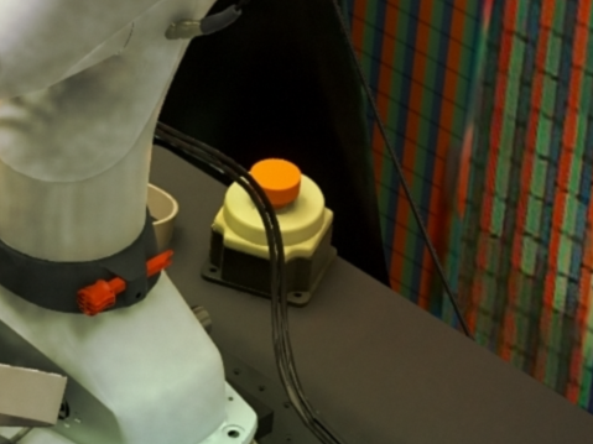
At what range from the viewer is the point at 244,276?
266.8 centimetres

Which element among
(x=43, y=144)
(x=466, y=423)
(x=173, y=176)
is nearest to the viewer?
(x=43, y=144)

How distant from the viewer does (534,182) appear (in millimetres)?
3304

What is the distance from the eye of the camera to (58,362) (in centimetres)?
240.0

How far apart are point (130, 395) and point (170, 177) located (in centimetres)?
42.7

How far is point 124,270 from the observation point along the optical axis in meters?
2.391

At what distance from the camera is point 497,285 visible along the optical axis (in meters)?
3.406

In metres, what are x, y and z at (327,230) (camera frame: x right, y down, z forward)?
(0.024, 0.007, 2.683)

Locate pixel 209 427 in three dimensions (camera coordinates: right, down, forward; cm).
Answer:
(-6.1, 14.4, 244.3)

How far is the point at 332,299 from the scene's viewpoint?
8.794 ft

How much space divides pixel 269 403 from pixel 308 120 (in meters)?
0.715

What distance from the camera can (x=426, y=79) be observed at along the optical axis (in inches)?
131.71

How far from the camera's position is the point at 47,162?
234.0 cm

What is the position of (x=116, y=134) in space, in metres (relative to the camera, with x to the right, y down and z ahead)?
(-0.120, -0.059, 2.343)

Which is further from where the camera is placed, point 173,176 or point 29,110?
point 173,176

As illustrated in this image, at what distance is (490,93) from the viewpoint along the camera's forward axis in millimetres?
3292

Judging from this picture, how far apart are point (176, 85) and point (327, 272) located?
22.86 inches

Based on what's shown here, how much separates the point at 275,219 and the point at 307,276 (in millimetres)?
181

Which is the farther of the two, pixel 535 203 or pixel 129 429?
pixel 535 203

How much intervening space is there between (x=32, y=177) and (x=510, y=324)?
114.8 centimetres

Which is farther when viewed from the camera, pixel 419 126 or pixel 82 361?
pixel 419 126

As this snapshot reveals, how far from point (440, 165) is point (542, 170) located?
0.440 ft

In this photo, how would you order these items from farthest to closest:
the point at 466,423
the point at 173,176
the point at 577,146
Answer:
the point at 577,146 → the point at 173,176 → the point at 466,423
